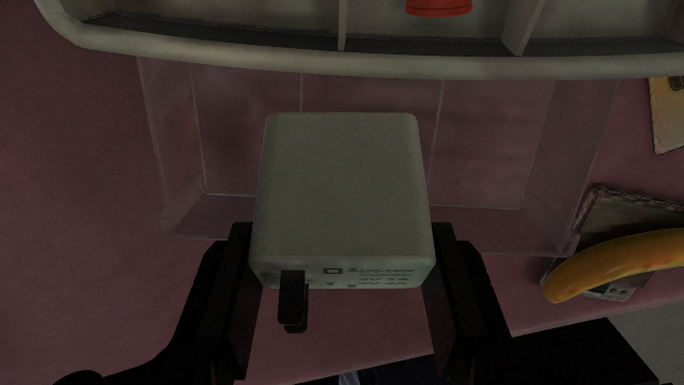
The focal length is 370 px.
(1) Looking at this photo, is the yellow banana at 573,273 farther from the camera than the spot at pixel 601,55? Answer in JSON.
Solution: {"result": true}
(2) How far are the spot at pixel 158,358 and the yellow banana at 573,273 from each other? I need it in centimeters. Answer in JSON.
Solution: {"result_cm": 39.2}
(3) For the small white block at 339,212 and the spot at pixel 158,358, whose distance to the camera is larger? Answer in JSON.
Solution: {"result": "small white block at 339,212"}
